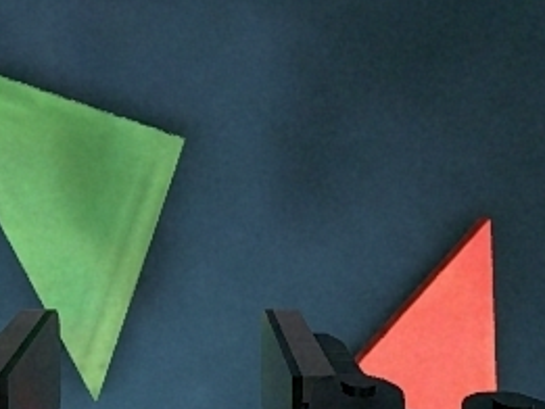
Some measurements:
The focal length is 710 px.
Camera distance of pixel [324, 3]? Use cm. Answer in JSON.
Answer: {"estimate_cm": 17.4}
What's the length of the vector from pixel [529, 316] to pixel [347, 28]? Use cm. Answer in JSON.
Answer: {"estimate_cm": 8.9}
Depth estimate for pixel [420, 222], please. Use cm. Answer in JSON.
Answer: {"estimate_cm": 18.6}
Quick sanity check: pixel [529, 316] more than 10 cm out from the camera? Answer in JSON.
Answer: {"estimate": true}
